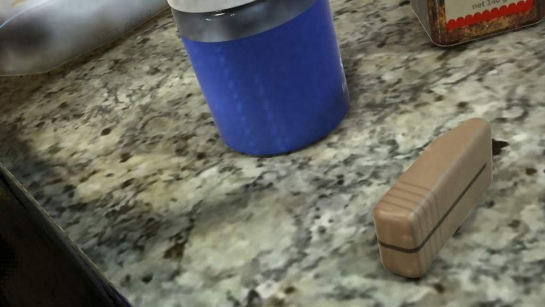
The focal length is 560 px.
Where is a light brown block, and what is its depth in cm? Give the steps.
Position in the image: (424, 187)
Opposite edges: (381, 262), (488, 121)
Size in the image = sqrt((488 - 381)^2 + (262 - 121)^2) = 177 px
Actual size ≈ 5.8 cm
Distance from the camera = focal length * actual size / size in the image = 560 * 5.8 / 177 = 18.4 cm
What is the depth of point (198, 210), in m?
0.236
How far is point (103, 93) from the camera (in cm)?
35.0
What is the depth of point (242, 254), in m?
0.209
